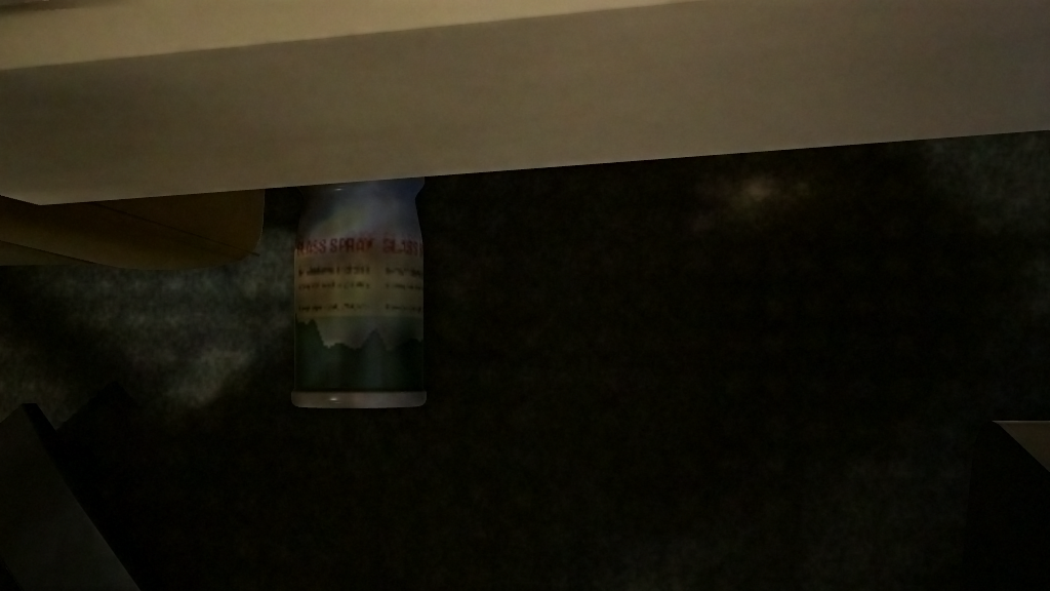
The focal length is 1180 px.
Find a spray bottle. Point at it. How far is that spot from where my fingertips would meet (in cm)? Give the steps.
Where the fingertips would meet: at (437, 505), depth ≈ 9.5 cm
Spray bottle: at (337, 300), depth ≈ 72.6 cm
Ahead = object depth - fingertip depth = 72.6 - 9.5 = 63.1 cm
Right of the fingertips ≈ -10.8 cm
Down from the fingertips ≈ -1.4 cm
Distance = √(ahead² + right² + down²) = √(63.1² + (-10.8)² + (-1.4)²) = 64.0 cm
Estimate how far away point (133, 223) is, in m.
0.558
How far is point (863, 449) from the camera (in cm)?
73.9
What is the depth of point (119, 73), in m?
0.176
